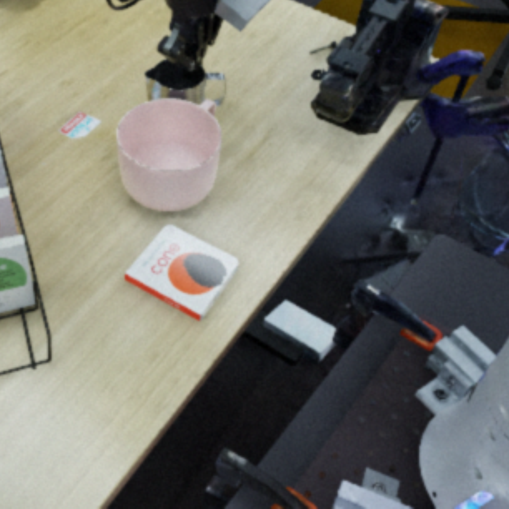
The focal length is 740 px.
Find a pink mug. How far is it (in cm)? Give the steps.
Position in the image: (157, 142)
Edges: (168, 98), (168, 211)
Size in the image = 211 - 98 = 113 px
Actual size ~ 14.4 cm
Distance = focal length * actual size / size in the image = 740 * 14.4 / 113 = 94.3 cm
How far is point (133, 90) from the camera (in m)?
1.063
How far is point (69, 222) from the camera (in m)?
0.893
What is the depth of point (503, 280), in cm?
90.4
